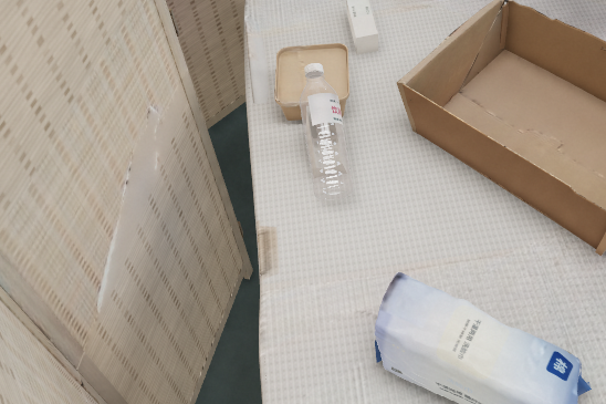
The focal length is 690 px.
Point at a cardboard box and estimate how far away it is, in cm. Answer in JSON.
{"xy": [477, 87], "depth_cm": 112.2}
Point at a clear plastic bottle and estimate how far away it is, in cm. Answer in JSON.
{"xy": [328, 180], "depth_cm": 97.1}
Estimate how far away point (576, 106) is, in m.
1.079
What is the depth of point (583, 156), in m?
1.022
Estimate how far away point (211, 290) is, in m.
1.552
